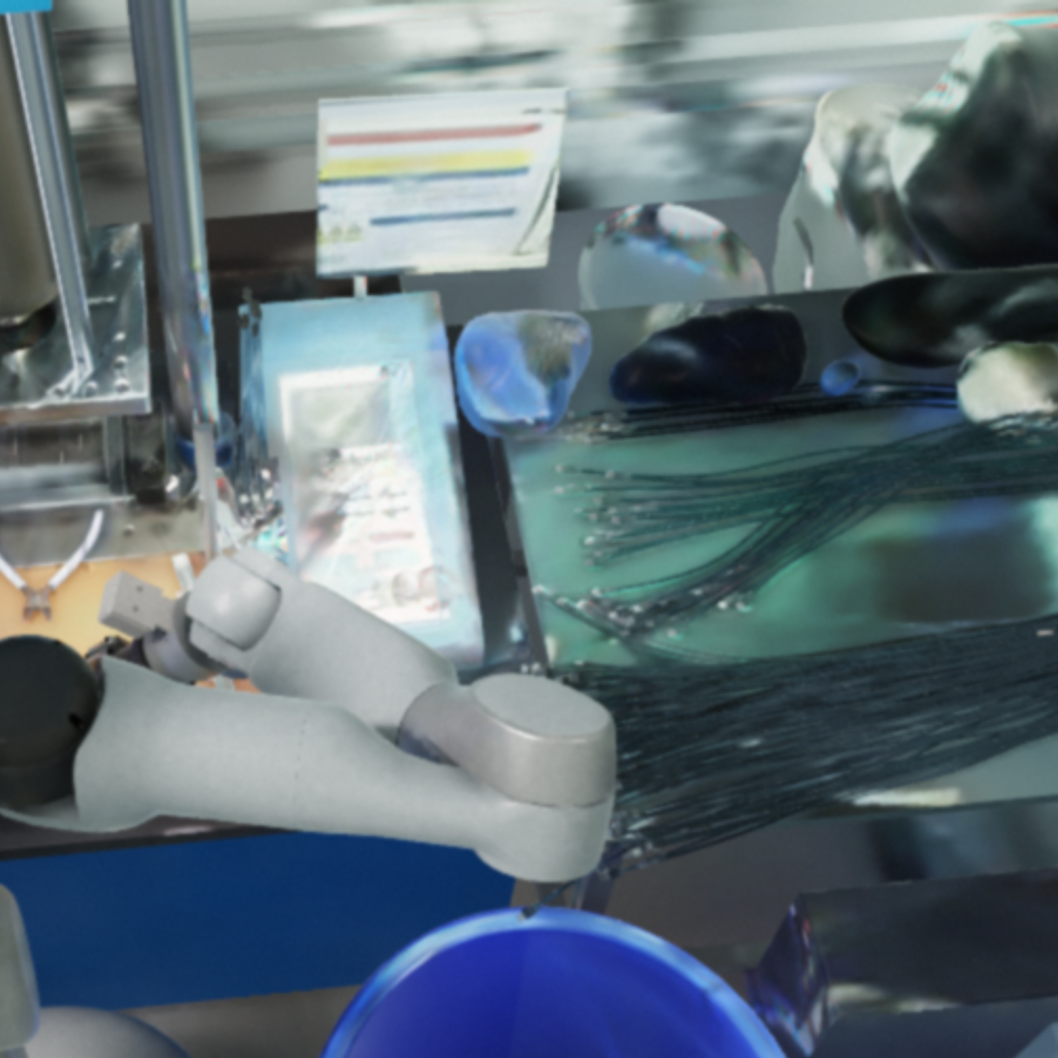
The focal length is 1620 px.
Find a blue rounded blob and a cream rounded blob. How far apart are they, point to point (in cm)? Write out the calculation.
Blue rounded blob: at (508, 355), depth ≈ 183.2 cm
Cream rounded blob: at (1029, 394), depth ≈ 187.8 cm
Difference in the image plane ≈ 61.0 cm
Depth difference = 187.8 - 183.2 = 4.6 cm
Straight-line distance = √(difference in the image plane² + depth difference²) = √(61.0² + 4.6²) = 61.2 cm
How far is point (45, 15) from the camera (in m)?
1.368
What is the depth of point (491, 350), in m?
1.833
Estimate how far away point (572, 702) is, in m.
1.066
